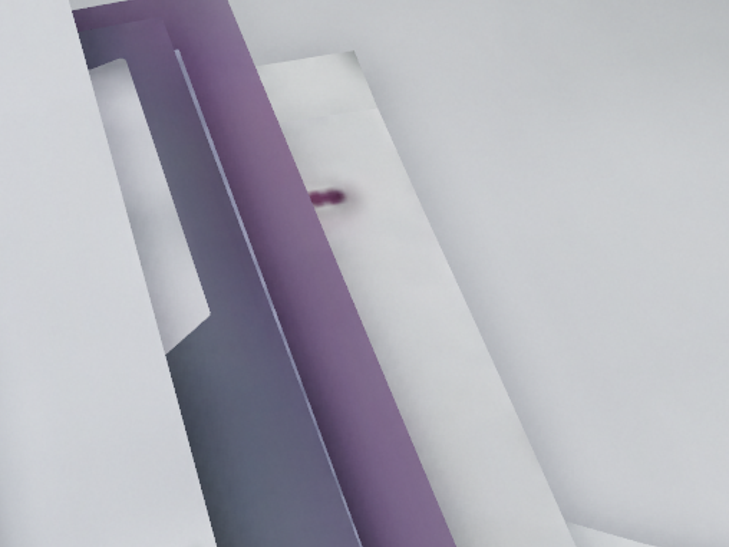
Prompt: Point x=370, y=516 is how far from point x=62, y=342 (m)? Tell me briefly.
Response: That's roughly 0.030 meters.

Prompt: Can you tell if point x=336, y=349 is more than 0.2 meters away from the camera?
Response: nope

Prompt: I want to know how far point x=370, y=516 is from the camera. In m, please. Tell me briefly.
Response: Roughly 0.130 meters from the viewpoint.

